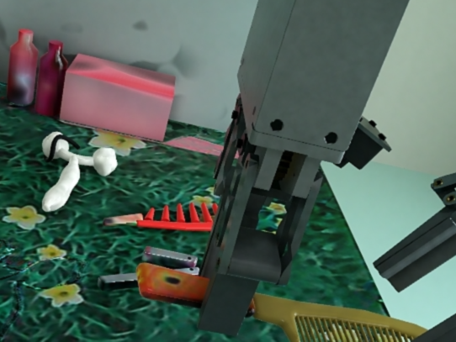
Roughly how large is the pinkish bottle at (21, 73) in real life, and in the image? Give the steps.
True size ~ 10.3 cm
Edges: (19, 104), (26, 29)
Apparent size = sqrt((26 - 19)**2 + (104 - 29)**2) = 75 px
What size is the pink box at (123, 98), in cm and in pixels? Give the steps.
True size ~ 14.6 cm
Edges: (63, 85), (170, 108)
Apparent size = sqrt((170 - 63)**2 + (108 - 85)**2) = 109 px
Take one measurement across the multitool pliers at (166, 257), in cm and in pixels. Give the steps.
True size ~ 5.2 cm
Edges: (143, 252), (195, 265)
Apparent size = sqrt((195 - 143)**2 + (265 - 252)**2) = 54 px
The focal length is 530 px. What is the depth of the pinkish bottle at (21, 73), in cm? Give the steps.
Depth = focal length * true size / apparent size = 530 * 10.3 / 75 = 72.8 cm
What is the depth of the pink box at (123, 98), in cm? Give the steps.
Depth = focal length * true size / apparent size = 530 * 14.6 / 109 = 71.0 cm
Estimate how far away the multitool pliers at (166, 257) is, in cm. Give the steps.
Depth = focal length * true size / apparent size = 530 * 5.2 / 54 = 51.0 cm
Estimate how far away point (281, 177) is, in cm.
24.3
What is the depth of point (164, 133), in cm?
74.3
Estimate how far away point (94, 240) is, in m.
0.52
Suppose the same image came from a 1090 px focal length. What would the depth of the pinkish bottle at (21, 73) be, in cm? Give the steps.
Depth = focal length * true size / apparent size = 1090 * 10.3 / 75 = 149.7 cm
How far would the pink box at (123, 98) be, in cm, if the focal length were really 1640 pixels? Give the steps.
Depth = focal length * true size / apparent size = 1640 * 14.6 / 109 = 219.7 cm
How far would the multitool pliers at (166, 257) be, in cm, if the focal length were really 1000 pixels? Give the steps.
Depth = focal length * true size / apparent size = 1000 * 5.2 / 54 = 96.3 cm
